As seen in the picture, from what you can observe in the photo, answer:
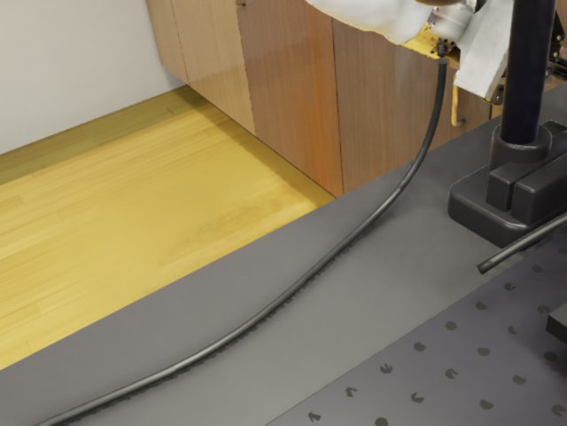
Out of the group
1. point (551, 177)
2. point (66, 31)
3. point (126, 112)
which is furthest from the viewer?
point (126, 112)

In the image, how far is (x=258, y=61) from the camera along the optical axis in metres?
1.728

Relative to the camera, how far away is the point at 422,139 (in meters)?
1.265

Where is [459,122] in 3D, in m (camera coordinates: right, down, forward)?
(0.301, -0.154, 1.132)

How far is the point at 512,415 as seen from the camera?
1.125ft

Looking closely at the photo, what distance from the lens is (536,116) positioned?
1.451 ft

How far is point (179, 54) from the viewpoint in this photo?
2.212 m

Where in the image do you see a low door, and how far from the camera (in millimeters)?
(291, 38), 1528 millimeters

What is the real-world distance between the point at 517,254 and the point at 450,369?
12.4 cm

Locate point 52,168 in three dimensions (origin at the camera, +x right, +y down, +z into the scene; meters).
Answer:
(-0.750, -0.145, 2.147)

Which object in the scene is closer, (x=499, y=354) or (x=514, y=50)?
(x=499, y=354)

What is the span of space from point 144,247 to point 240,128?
0.623 m

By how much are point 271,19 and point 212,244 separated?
23.34 inches

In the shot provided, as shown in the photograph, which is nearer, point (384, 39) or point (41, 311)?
point (384, 39)

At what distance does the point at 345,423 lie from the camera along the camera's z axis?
1.149 feet

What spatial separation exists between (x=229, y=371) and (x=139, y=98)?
2.163 meters

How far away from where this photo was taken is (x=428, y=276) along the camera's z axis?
448 millimetres

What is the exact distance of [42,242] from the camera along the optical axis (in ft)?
6.034
